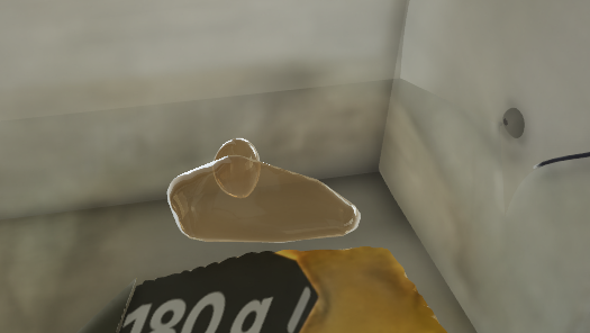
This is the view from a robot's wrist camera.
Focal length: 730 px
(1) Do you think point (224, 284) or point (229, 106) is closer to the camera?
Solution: point (224, 284)
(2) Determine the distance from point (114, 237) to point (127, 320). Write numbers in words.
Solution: sixty-two millimetres
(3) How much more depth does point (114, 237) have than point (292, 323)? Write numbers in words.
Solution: sixty-four millimetres
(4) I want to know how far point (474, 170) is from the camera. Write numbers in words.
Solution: two hundred twenty-two millimetres
